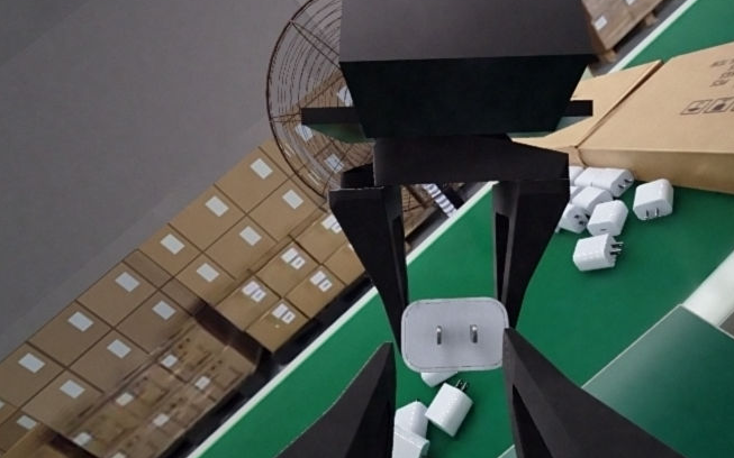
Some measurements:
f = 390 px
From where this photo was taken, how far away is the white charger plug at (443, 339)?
5.8 inches
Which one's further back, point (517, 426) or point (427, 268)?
Point (427, 268)
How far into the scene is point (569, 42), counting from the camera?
2.2 inches
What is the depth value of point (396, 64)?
2.5 inches
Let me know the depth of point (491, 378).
17.9 inches
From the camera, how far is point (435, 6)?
2.5 inches
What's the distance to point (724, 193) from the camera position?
14.4 inches
